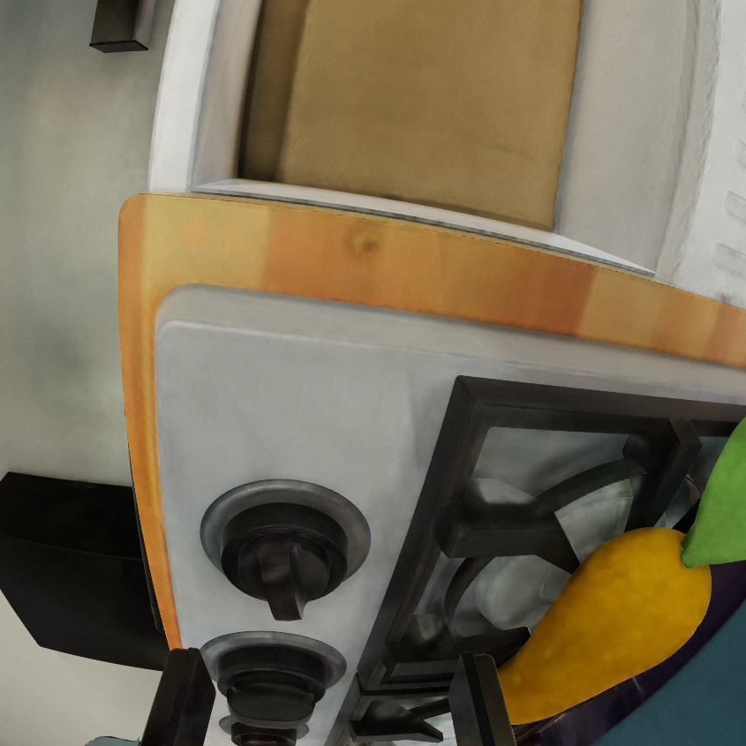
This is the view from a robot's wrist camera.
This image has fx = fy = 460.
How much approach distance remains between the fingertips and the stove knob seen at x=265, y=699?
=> 1.0 in
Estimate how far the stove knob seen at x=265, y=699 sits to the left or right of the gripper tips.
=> left 1.1 in
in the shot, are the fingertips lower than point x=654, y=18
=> yes
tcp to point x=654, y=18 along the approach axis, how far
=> 3.5 in
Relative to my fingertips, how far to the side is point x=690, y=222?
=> right 4.4 in
